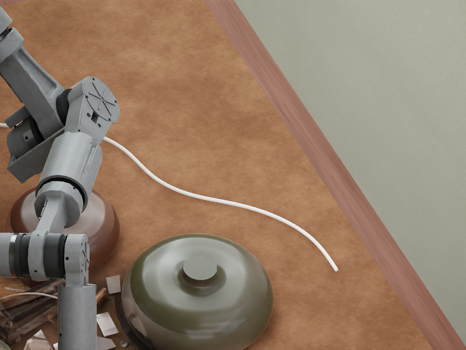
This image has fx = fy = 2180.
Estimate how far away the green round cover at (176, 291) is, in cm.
253.9
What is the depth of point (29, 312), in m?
2.525
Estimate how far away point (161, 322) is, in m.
2.508
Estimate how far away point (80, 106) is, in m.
2.436
